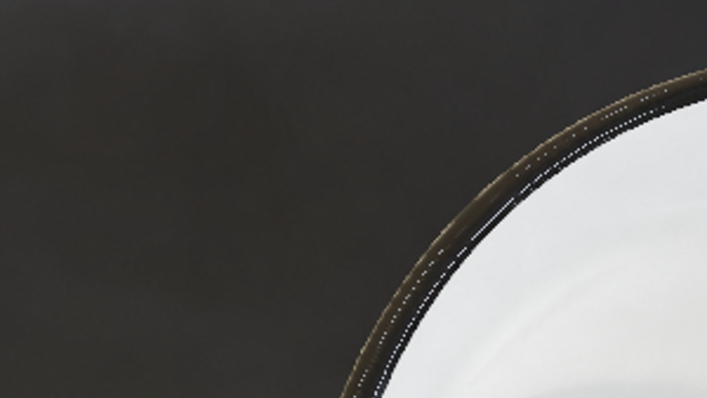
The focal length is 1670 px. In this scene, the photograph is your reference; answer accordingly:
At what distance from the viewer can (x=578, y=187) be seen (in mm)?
128

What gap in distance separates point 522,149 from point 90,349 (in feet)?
0.266

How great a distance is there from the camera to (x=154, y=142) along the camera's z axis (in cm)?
27.6

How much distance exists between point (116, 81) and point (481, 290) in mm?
163

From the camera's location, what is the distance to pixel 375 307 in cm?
27.2

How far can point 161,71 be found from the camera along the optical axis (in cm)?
28.1

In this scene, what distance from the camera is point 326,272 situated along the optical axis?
0.895 feet

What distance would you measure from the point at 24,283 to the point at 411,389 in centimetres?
15.4

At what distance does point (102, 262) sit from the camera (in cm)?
26.7

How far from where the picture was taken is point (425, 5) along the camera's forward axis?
293 mm

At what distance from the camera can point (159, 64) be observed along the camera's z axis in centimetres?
28.1

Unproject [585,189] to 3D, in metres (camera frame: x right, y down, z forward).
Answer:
(0.018, -0.001, 0.129)

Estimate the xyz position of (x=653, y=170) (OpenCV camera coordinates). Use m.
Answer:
(0.024, -0.002, 0.132)

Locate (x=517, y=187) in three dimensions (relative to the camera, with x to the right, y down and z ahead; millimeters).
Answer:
(12, -1, 125)

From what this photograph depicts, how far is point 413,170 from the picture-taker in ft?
0.924
